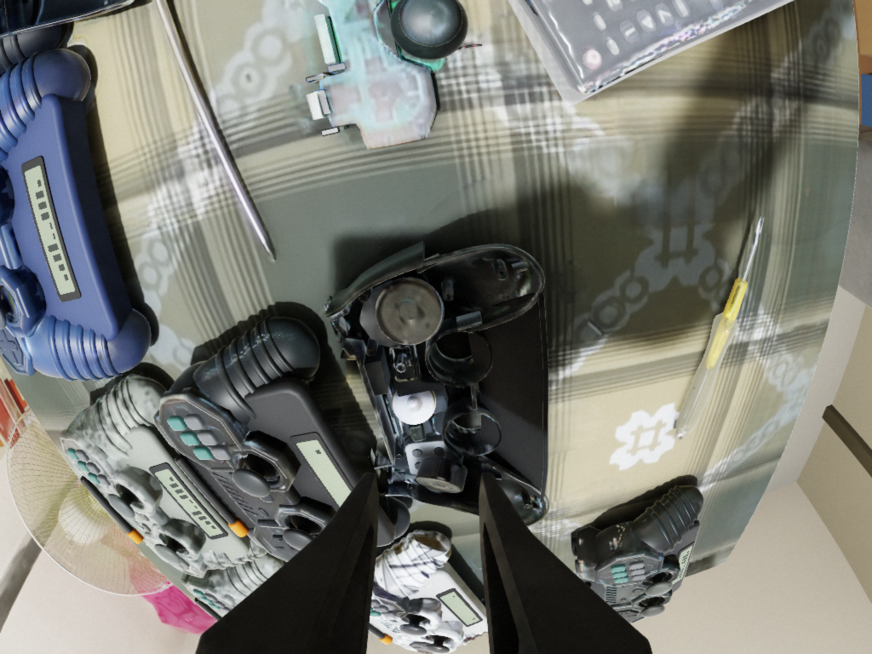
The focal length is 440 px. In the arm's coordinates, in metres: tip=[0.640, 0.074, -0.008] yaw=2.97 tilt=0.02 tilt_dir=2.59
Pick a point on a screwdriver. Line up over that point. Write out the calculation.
Screwdriver: at (686, 419)
Going straight down, the gripper lands at: (428, 360)
Offset right in the image ≈ 0.146 m
Offset up in the image ≈ -0.048 m
Image right, in the arm's axes = (cos(yaw), sin(yaw)) = (cos(2.97), sin(2.97)) = (-0.985, 0.171)
Image up, in the arm's axes = (-sin(yaw), cos(yaw)) = (-0.171, -0.985)
Move = offset right × image right + offset up × image up = 0.146 × (-0.985, 0.171) + (-0.048) × (-0.171, -0.985) = (-0.136, 0.072) m
Goal = tip + move = (0.640, 0.074) + (-0.136, 0.072) = (0.504, 0.146) m
Distance to move = √((-0.136)² + 0.072²) = 0.154 m
Lined up before the move (within 0.02 m)? 0.154 ≥ 0.02, so no
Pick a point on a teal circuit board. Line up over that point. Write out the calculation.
Teal circuit board: at (387, 33)
Going straight down, the gripper lands at: (428, 360)
Offset right in the image ≈ -0.014 m
Offset up in the image ≈ 0.131 m
Image right, in the arm's axes = (cos(yaw), sin(yaw)) = (cos(2.97), sin(2.97)) = (-0.985, 0.171)
Image up, in the arm's axes = (-sin(yaw), cos(yaw)) = (-0.171, -0.985)
Move = offset right × image right + offset up × image up = -0.014 × (-0.985, 0.171) + 0.131 × (-0.171, -0.985) = (-0.009, -0.131) m
Goal = tip + move = (0.640, 0.074) + (-0.009, -0.131) = (0.631, -0.057) m
Distance to move = √((-0.009)² + (-0.131)²) = 0.131 m
Lined up before the move (within 0.02 m)? 0.131 ≥ 0.02, so no
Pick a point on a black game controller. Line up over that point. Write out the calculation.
Black game controller: at (255, 470)
Going straight down, the gripper lands at: (428, 360)
Offset right in the image ≈ -0.078 m
Offset up in the image ≈ -0.039 m
Image right, in the arm's axes = (cos(yaw), sin(yaw)) = (cos(2.97), sin(2.97)) = (-0.985, 0.171)
Image up, in the arm's axes = (-sin(yaw), cos(yaw)) = (-0.171, -0.985)
Move = offset right × image right + offset up × image up = -0.078 × (-0.985, 0.171) + (-0.039) × (-0.171, -0.985) = (0.083, 0.025) m
Goal = tip + move = (0.640, 0.074) + (0.083, 0.025) = (0.723, 0.099) m
Distance to move = √(0.083² + 0.025²) = 0.087 m
Lined up before the move (within 0.02 m)? 0.087 ≥ 0.02, so no
